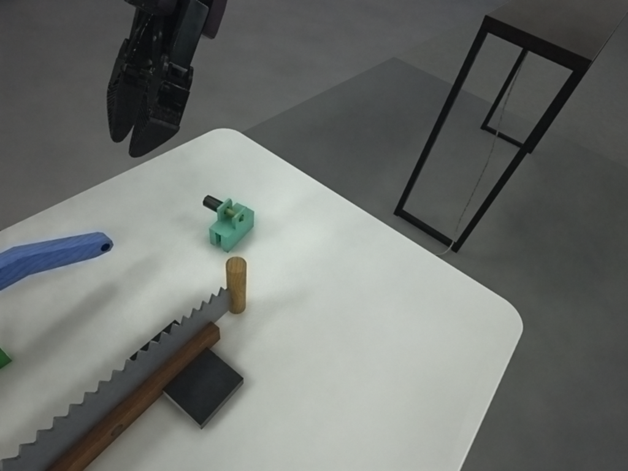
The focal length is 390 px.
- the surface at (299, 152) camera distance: 2.02 m.
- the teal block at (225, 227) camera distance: 0.52 m.
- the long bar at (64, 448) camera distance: 0.33 m.
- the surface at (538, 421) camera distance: 1.27 m.
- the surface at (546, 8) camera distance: 1.34 m.
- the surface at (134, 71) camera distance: 0.37 m.
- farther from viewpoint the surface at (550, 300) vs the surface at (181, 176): The surface at (550, 300).
